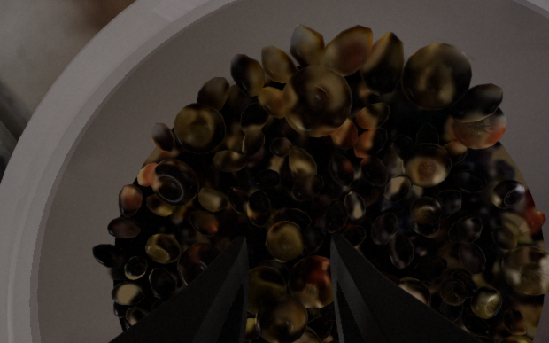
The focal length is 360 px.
the depth at the olive slice at (311, 278) in cm? Just the number.

12.0

Find the distance between the spot at (474, 289) and the camera. In cm, please. Just the number.

12.6

Does the spot at (475, 195) sit beyond the 30 centimeters mark from the camera?

no

Camera-to-spot at (461, 70) range in cm? Just the number.

11.2

What's the z-distance of the spot at (537, 227) from the camera in cm? Just the number.

12.9

